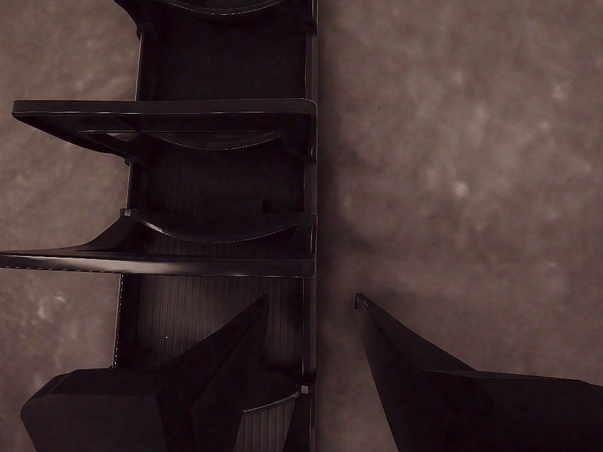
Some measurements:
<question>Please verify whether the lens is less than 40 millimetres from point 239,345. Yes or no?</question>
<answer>No</answer>
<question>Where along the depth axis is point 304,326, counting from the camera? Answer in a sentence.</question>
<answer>The distance from the camera to point 304,326 is 119 millimetres.</answer>
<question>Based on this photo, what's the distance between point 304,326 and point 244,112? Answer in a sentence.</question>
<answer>The 3D distance between point 304,326 and point 244,112 comes to 100 millimetres.</answer>
